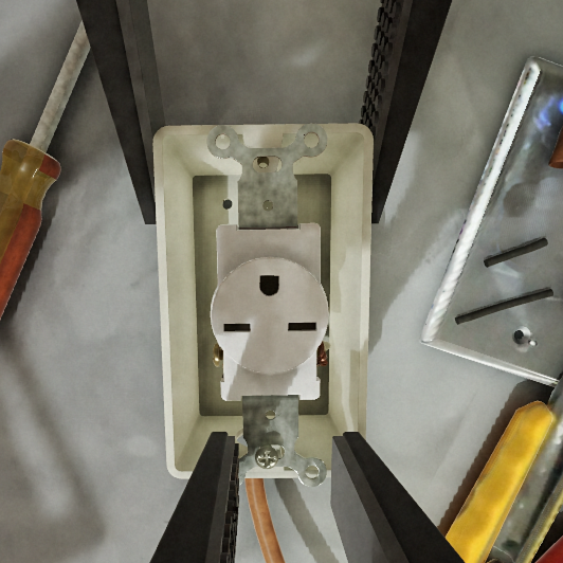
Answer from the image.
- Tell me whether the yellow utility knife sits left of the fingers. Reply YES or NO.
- NO
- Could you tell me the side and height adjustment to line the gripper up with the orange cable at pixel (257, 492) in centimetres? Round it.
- left 1 centimeter and down 3 centimeters
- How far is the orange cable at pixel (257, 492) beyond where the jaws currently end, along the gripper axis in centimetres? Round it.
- about 4 centimeters
